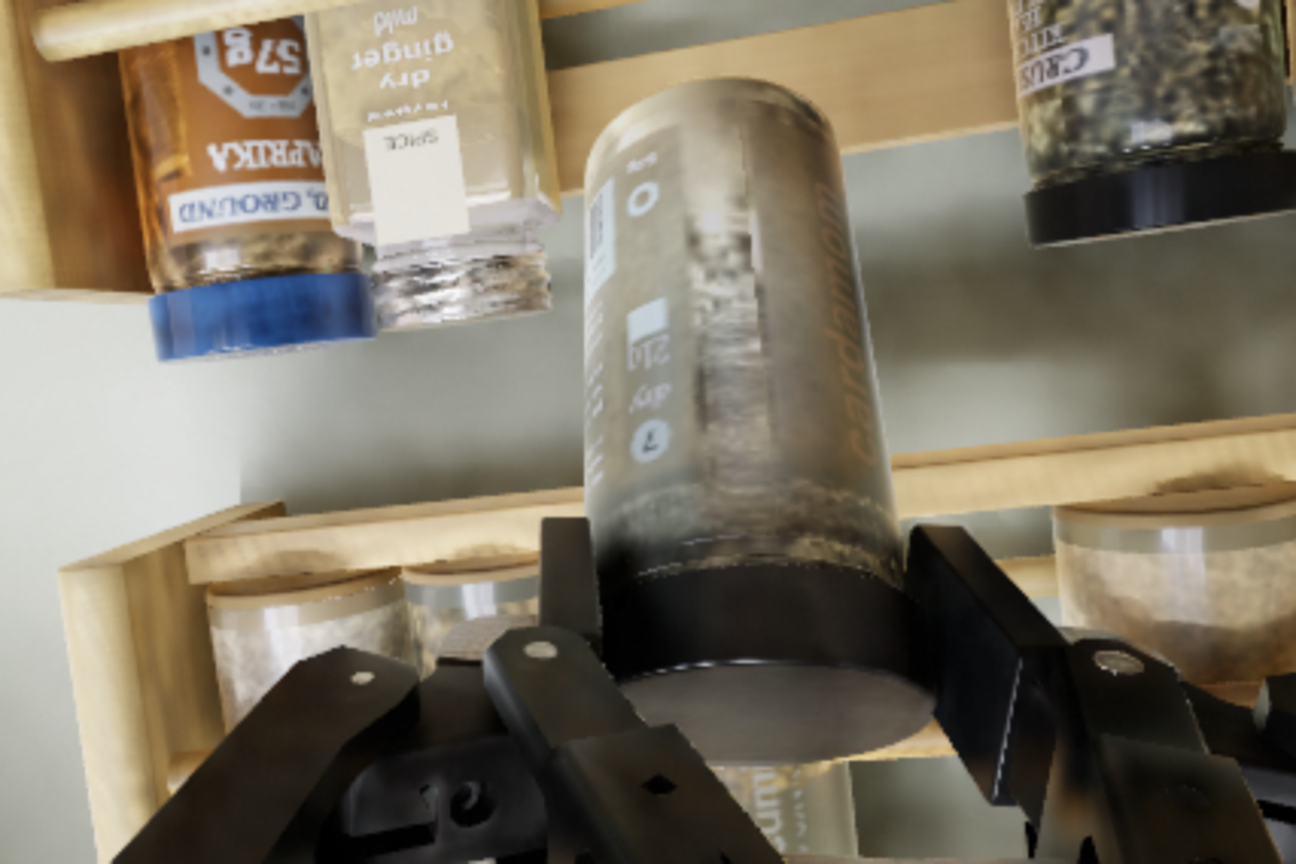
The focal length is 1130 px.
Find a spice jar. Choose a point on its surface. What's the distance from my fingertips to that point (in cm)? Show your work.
Where the fingertips would meet: at (740, 575), depth ≈ 16.8 cm
Spice jar: at (740, 287), depth ≈ 16.9 cm
Ahead = object depth - fingertip depth = 16.9 - 16.8 = 0.1 cm
Right of the fingertips ≈ 0.0 cm
Down from the fingertips ≈ -4.3 cm
Straight-line distance = sqrt(ahead^2 + right^2 + down^2) = sqrt(0.1^2 + 0.0^2 + (-4.3)^2) = 4.3 cm
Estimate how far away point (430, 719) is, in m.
0.117
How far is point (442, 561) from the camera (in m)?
0.249
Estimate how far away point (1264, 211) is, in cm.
20.8
